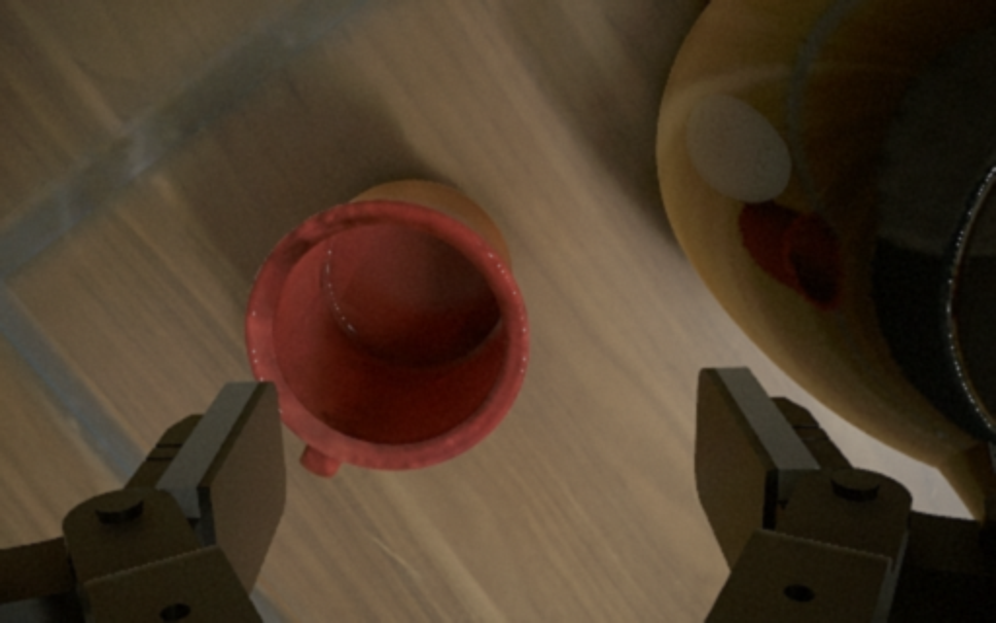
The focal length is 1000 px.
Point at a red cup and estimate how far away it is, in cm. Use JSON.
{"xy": [428, 318], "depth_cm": 40.3}
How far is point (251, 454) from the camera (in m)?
0.14
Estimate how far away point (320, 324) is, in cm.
38.4
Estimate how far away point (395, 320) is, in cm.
40.4
